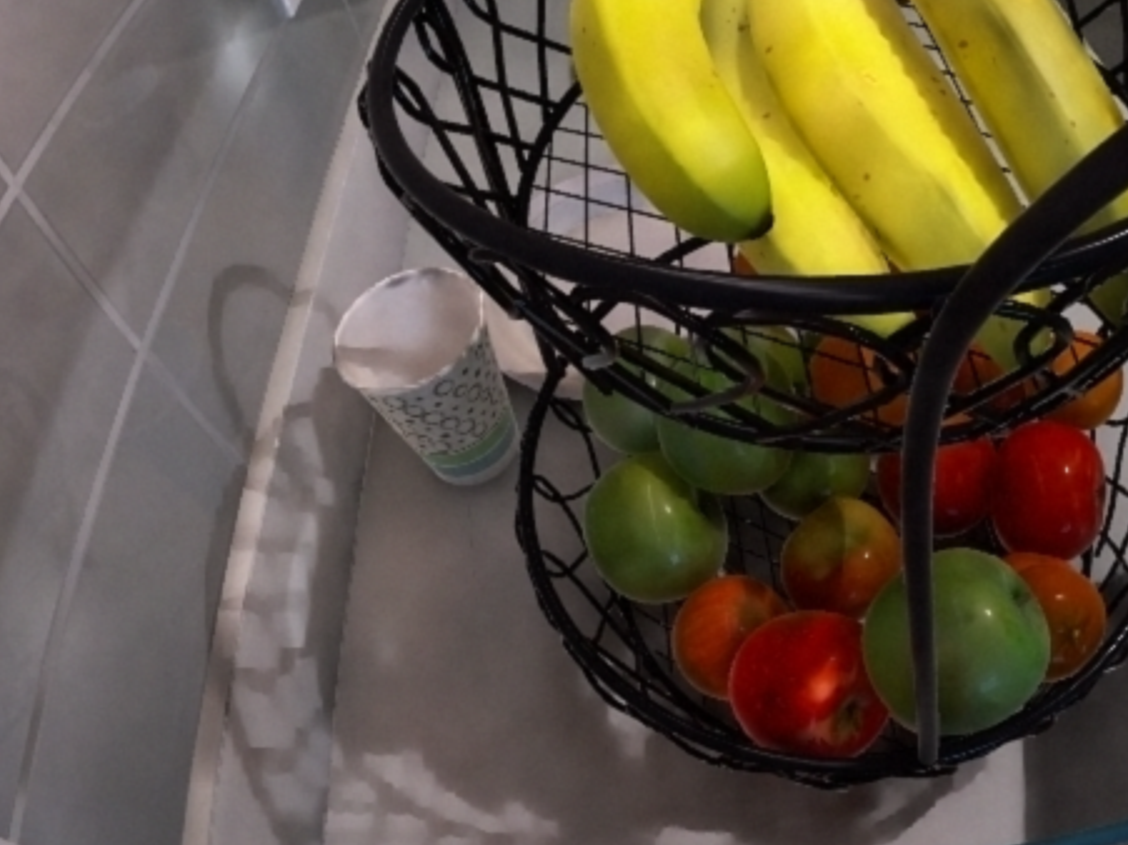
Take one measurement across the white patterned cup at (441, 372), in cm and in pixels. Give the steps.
Actual size: about 7.7 cm
Edge pixels: (390, 424), (487, 327)
Size in the image = sqrt((487 - 390)^2 + (424 - 327)^2) = 137 px
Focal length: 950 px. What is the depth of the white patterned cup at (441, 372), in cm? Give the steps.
Distance from the camera = focal length * actual size / size in the image = 950 * 7.7 / 137 = 53.4 cm
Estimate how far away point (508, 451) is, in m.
0.56
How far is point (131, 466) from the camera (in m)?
0.37
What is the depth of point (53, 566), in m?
0.31
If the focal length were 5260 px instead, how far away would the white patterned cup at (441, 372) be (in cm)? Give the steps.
Distance from the camera = focal length * actual size / size in the image = 5260 * 7.7 / 137 = 295.6 cm
